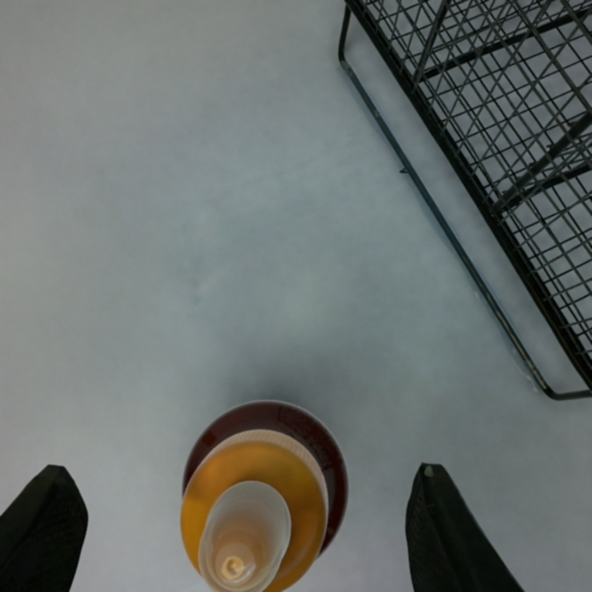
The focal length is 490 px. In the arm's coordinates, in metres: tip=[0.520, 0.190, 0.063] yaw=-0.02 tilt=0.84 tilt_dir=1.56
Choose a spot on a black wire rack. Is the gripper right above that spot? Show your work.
Black wire rack: at (429, 120)
Spot straight below the gripper: (248, 485)
Gap right in the picture ≈ 0.074 m
Gap up in the picture ≈ 0.152 m
Picture right, in the arm's axes = (cos(yaw), sin(yaw)) = (cos(-0.02), sin(-0.02)) = (1.000, -0.020)
Picture up, in the arm's axes = (-sin(yaw), cos(yaw)) = (0.020, 1.000)
Move = gap right · picture right + gap up · picture up = 0.074 · (1.000, -0.020) + 0.152 · (0.020, 1.000) = (0.077, 0.151) m
Target = tip + move = (0.520, 0.190) + (0.077, 0.151) = (0.597, 0.341) m
Length of the move = √(0.077² + 0.151²) = 0.169 m
Lined up (within 0.02 m)? 0.169 ≥ 0.02, so no
